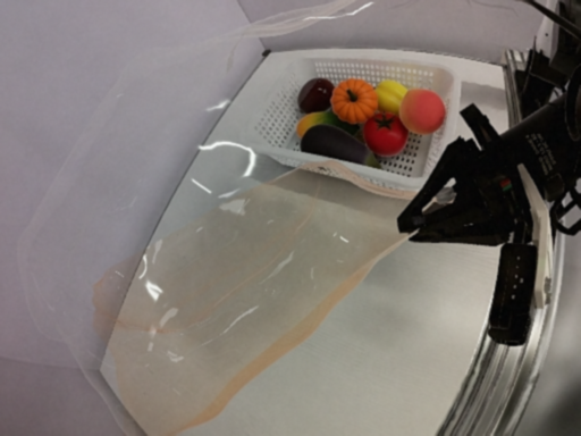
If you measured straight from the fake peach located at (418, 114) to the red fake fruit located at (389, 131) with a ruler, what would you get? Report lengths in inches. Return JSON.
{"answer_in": 2.3}
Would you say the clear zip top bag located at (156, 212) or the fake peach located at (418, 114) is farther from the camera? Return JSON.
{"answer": "fake peach"}
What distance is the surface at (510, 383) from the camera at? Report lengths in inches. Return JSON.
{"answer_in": 8.9}
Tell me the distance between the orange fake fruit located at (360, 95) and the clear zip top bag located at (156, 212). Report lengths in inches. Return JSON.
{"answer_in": 15.2}
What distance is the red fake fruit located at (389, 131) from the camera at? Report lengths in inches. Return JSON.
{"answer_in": 15.0}
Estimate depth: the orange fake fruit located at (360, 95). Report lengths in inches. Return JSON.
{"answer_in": 15.3}
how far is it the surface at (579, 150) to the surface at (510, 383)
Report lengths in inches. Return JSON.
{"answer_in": 13.0}
